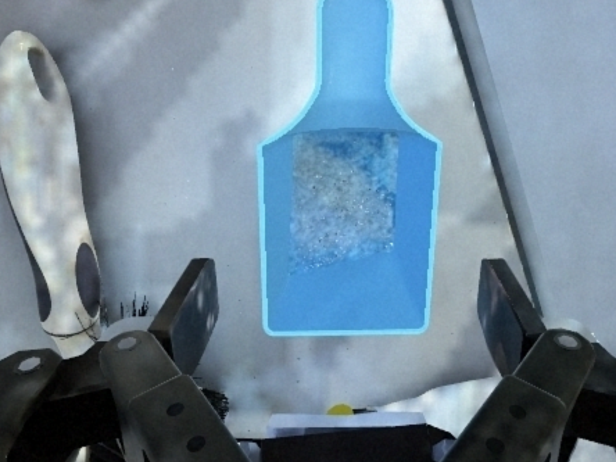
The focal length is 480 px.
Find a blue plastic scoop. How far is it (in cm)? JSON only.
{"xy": [362, 261], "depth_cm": 21.0}
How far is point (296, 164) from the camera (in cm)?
19.8
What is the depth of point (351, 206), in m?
0.207
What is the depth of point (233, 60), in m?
0.188
